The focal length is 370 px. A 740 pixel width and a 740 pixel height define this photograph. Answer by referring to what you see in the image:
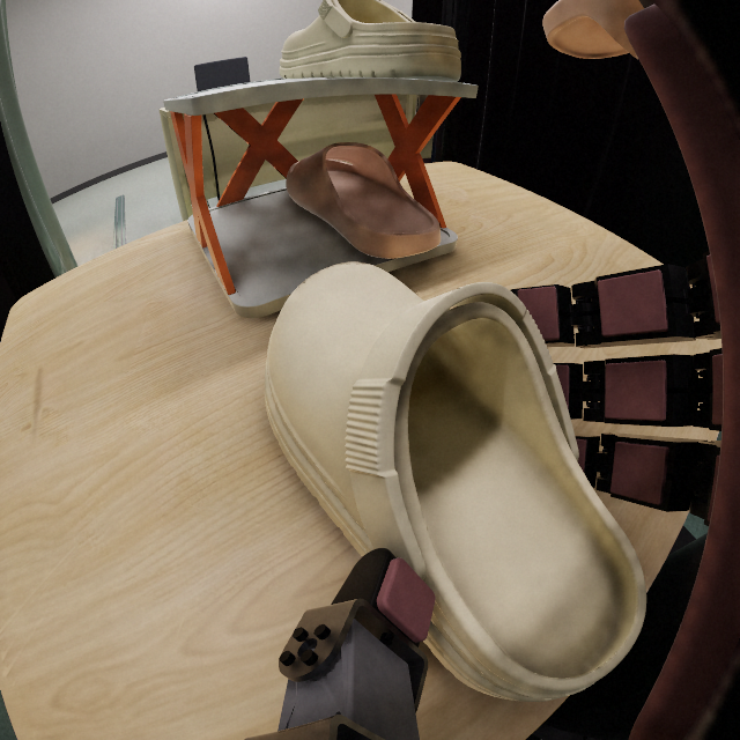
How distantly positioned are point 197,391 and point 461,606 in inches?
8.14

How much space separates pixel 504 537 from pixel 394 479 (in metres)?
0.07

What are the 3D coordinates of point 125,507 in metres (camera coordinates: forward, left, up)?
(0.169, 0.142, -0.079)

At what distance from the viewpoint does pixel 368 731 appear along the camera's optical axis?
1.79 inches

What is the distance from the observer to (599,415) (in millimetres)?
143

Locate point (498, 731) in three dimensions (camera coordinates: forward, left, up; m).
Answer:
(0.098, -0.057, -0.160)

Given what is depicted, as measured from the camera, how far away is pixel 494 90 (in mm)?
1253

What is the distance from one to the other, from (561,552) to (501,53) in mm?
1833

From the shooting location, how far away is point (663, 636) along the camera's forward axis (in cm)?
12.0

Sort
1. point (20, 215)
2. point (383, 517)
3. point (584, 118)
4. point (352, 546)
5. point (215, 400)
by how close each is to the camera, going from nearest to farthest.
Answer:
point (383, 517), point (352, 546), point (215, 400), point (20, 215), point (584, 118)

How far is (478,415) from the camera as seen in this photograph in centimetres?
18.0

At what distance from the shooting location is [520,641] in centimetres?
10.5

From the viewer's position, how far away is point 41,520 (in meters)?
0.15

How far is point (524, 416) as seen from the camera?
5.86 inches

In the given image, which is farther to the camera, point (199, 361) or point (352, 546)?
point (199, 361)

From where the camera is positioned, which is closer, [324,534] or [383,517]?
[383,517]

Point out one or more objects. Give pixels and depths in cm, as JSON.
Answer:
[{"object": "slipper", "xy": [340, 200], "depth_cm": 34.5}, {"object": "cream clog", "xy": [523, 542], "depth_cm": 13.5}]

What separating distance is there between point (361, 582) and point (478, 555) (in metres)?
0.06
